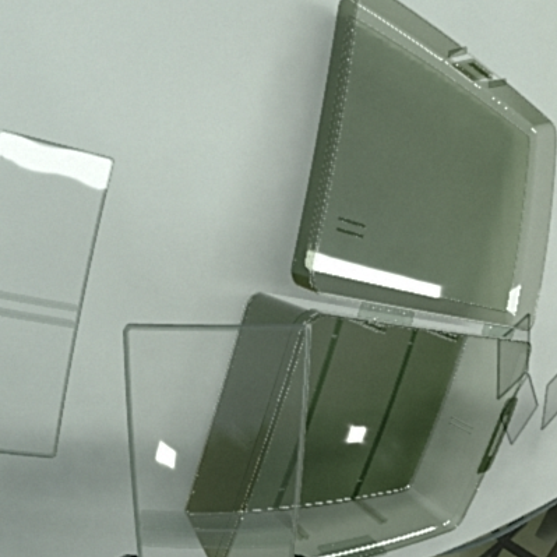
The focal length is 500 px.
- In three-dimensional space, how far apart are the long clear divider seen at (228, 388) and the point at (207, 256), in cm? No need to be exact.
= 8
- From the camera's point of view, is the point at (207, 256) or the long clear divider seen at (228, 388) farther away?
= point at (207, 256)
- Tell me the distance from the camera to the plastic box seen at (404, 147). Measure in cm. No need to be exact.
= 20
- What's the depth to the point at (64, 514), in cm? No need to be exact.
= 18
